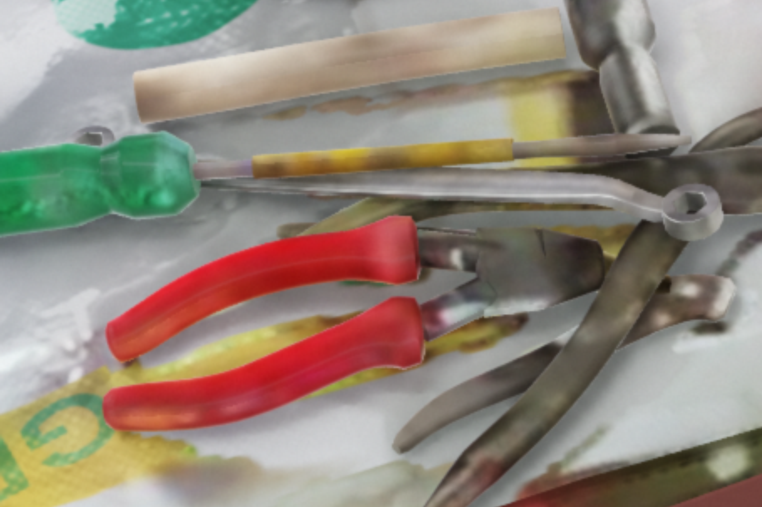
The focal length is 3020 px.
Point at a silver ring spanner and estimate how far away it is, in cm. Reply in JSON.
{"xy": [434, 188], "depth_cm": 107.2}
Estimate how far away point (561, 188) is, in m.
1.060
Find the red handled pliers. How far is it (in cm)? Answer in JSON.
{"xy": [536, 266], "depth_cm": 105.6}
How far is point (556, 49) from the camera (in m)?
1.126
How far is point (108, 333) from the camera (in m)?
1.049
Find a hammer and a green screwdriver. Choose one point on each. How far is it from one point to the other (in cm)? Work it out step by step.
Hammer: at (474, 40), depth ≈ 112.2 cm
Green screwdriver: at (36, 186), depth ≈ 107.4 cm
Difference in the image plane ≈ 16.2 cm
Depth difference = 112.2 - 107.4 = 4.8 cm
Total distance = √(difference in the image plane² + depth difference²) = √(16.2² + 4.8²) = 16.9 cm
